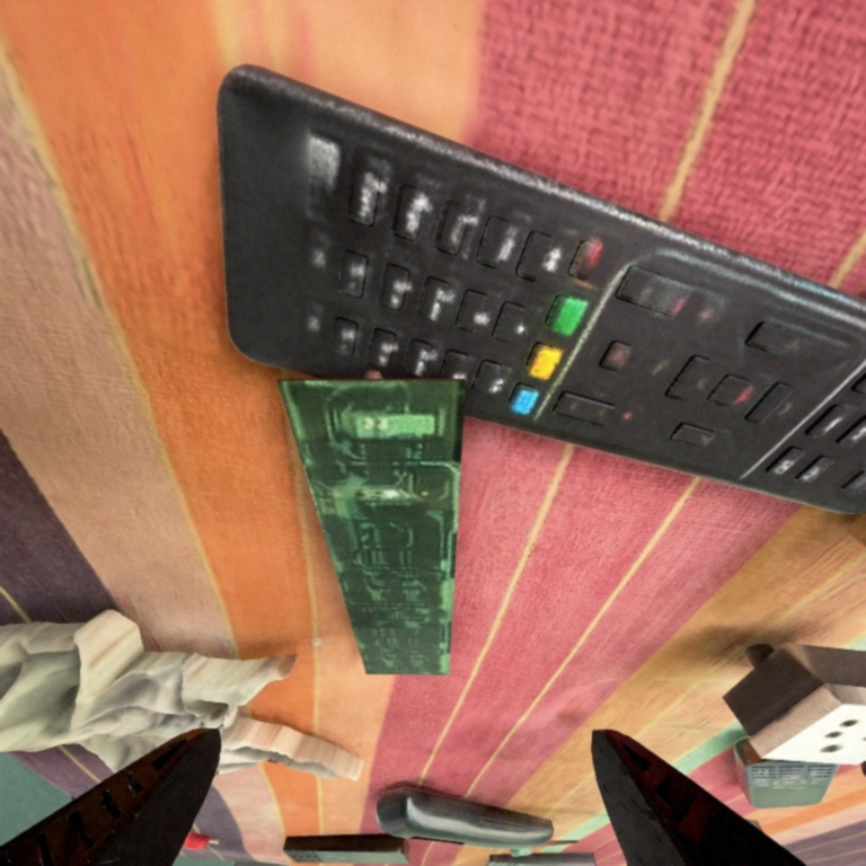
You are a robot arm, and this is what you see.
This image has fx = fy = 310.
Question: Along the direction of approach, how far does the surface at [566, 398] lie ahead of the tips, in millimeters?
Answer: 9 millimeters

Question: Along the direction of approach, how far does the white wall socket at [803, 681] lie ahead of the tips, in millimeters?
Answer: 38 millimeters

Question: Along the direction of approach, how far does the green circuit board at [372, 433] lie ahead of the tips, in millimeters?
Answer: 11 millimeters

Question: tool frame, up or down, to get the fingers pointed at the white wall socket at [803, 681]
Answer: down

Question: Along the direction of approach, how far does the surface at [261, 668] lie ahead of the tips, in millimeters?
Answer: 58 millimeters

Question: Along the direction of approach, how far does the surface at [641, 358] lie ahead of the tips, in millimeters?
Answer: 7 millimeters

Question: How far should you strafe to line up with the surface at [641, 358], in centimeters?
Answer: 5.0 centimeters right

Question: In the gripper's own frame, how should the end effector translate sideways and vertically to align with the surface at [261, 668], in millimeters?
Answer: 72 millimeters left, 56 millimeters down

